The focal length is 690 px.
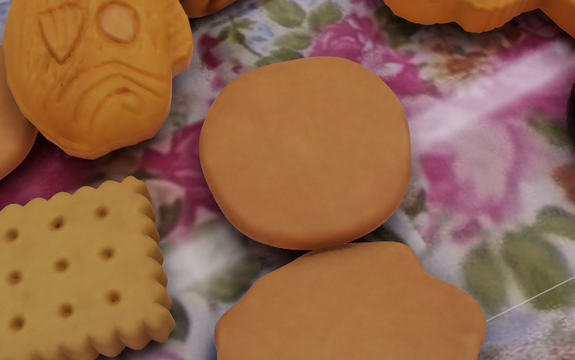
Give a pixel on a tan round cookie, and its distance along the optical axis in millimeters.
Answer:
(283,124), 134 millimeters

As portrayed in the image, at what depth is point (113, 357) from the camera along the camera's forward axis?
0.124m

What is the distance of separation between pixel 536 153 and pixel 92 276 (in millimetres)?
91

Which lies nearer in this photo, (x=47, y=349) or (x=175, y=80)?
(x=47, y=349)

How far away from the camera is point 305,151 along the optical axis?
130 mm

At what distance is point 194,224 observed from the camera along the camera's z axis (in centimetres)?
13.6

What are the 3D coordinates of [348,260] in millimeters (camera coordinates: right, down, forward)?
(11, 14, 123)

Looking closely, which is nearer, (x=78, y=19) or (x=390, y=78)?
(x=78, y=19)

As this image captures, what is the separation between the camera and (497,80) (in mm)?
151

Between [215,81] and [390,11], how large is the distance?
0.046 m

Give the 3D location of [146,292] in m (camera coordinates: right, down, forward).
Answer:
(-0.024, 0.019, 0.120)

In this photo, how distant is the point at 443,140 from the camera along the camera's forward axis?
144mm

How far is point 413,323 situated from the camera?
11.1 cm

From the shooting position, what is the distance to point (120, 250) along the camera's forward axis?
12.4cm

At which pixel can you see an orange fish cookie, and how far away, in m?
(95, 98), 0.131 m

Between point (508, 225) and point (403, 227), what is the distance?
21 mm

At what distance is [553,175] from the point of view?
0.139 metres

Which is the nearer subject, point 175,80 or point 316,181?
point 316,181

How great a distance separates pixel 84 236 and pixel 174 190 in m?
0.021
